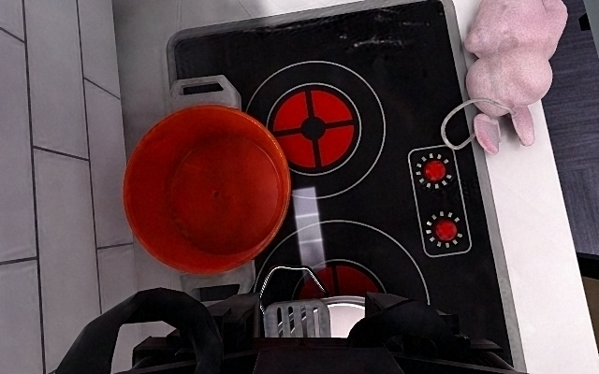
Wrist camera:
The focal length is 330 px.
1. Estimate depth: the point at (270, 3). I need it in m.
Depth: 0.220 meters.
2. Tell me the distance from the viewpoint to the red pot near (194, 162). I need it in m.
Around 0.204 meters.
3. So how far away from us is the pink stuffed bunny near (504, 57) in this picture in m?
That's 0.183 meters.
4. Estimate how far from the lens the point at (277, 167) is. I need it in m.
I'd estimate 0.200 meters.
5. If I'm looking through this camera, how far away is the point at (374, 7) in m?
The camera is 0.212 meters from the point at (374, 7).
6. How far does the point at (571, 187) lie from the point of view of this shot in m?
I'd say 0.819 meters.
